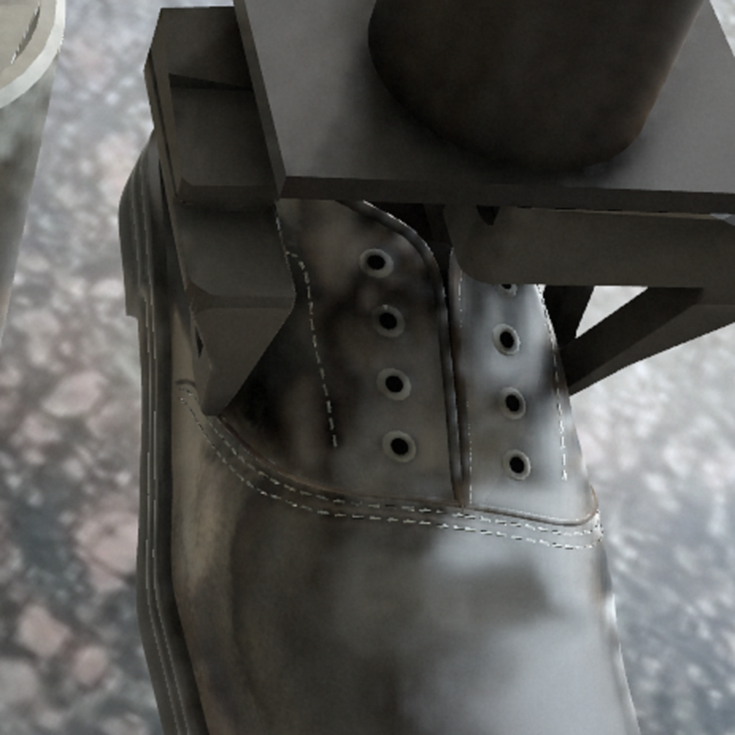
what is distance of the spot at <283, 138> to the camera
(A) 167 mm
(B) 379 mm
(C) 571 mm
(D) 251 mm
(B)

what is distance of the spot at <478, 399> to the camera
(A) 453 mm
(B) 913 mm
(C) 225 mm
(A)

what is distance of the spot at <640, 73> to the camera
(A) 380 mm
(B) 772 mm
(A)

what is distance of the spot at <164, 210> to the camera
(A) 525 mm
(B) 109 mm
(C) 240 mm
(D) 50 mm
(A)

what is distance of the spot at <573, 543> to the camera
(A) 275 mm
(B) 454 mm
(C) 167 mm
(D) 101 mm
(B)

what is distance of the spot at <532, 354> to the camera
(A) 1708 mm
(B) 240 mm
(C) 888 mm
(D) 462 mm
(D)

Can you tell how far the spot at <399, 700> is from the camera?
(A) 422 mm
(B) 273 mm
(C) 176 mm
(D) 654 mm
(A)

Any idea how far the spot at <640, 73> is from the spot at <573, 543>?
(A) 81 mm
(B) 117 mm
(B)

